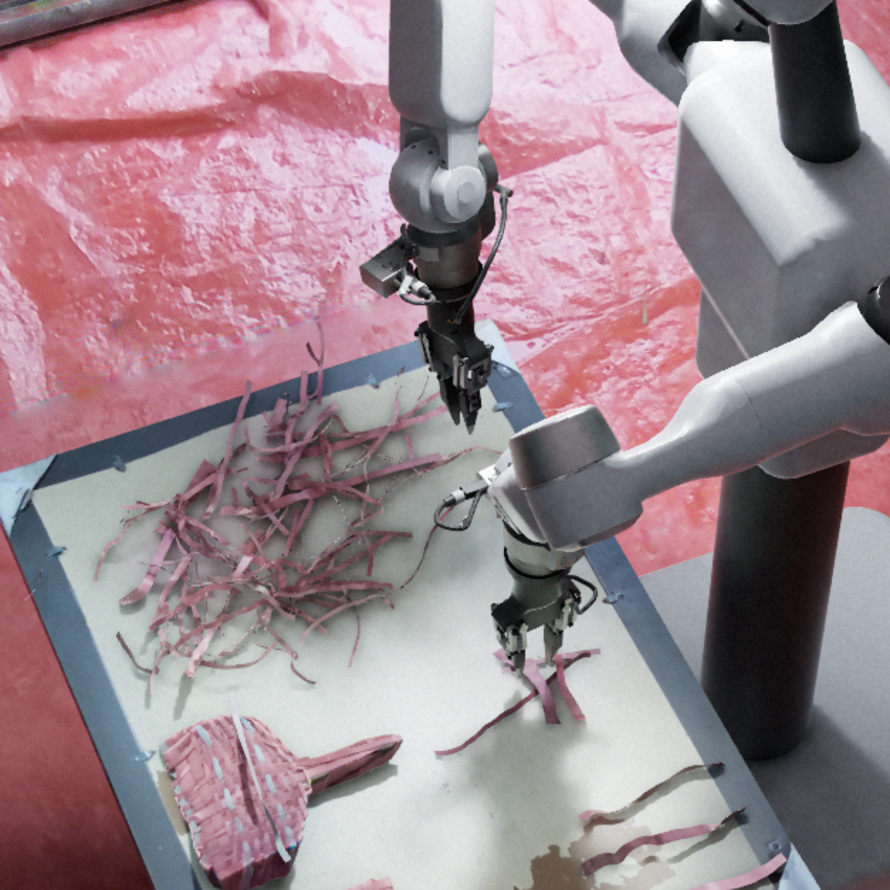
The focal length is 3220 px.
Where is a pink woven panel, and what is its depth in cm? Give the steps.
Pixel: (281, 774)
Edges: (186, 821), (400, 733)
Size in the image = sqrt((400 - 186)**2 + (821 - 733)**2) = 231 px
Real size ~ 23.3 cm
Distance = focal length * real size / size in the image = 3220 * 23.3 / 231 = 324.8 cm
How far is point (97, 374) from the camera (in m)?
4.315
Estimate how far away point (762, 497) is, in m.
3.274
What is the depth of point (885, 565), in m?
3.814
